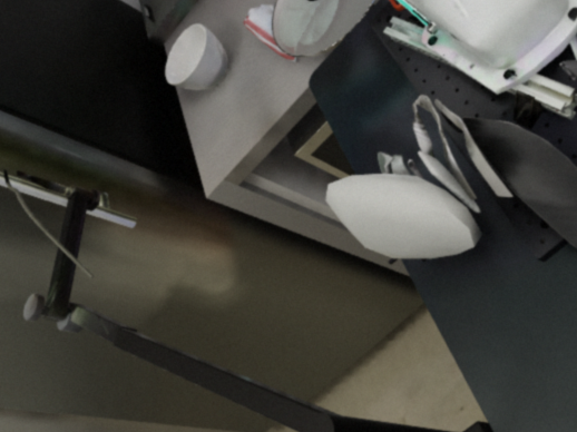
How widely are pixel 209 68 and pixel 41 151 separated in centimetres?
33.9

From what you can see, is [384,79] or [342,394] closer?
[384,79]

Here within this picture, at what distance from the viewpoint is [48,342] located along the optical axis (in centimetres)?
146.3

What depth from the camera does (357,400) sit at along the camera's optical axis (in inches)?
77.88

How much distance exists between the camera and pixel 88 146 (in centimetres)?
119.9

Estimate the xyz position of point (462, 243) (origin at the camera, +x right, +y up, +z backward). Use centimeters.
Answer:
(16.4, -2.6, -60.4)

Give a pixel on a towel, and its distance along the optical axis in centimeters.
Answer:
(263, 13), 117.5 centimeters

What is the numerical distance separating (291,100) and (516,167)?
22.66 inches

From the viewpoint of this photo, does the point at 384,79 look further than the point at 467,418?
No

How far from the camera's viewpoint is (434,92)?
79.2cm

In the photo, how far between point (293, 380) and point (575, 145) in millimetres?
1397

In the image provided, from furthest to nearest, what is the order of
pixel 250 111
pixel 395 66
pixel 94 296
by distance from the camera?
1. pixel 94 296
2. pixel 250 111
3. pixel 395 66

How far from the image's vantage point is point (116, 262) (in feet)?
4.388

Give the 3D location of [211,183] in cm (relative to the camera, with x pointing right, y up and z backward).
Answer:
(-14.1, 6.1, -120.9)

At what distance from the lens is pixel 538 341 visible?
0.615 metres

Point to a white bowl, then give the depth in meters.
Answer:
(205, 58), 1.230 meters

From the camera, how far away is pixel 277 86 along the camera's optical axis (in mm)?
1147

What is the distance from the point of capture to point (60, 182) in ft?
3.802

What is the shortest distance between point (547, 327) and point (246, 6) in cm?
94.2
